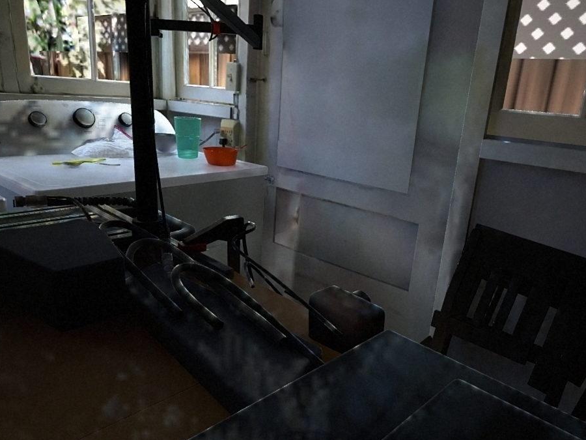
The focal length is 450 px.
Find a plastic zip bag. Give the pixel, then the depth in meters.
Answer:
(111, 148), 1.517 meters

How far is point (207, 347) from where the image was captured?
41.8 cm

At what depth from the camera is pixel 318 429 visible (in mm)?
238

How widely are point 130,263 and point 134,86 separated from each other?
0.239 m

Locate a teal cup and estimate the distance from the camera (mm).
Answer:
[191,139], 1598 mm

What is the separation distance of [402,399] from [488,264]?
1.130 m

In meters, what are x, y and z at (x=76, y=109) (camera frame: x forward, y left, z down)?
(1.593, 0.742, -0.378)

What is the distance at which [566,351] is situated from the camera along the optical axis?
108.6 centimetres

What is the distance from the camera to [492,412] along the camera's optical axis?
221 millimetres

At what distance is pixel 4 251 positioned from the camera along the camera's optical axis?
53.1 cm

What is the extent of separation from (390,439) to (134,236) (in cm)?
54.2

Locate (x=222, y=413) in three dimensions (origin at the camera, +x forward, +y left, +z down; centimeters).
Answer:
(37.8, 5.8, 16.1)

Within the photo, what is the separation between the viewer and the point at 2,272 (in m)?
0.544

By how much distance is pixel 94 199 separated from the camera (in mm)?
706

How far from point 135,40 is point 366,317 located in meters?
0.453

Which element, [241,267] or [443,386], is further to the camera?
[241,267]

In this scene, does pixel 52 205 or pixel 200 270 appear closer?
pixel 200 270

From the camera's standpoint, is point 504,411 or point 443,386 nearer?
point 504,411

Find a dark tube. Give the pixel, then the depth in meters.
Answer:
[256,318], 0.452 meters

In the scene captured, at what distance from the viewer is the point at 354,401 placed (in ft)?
0.858
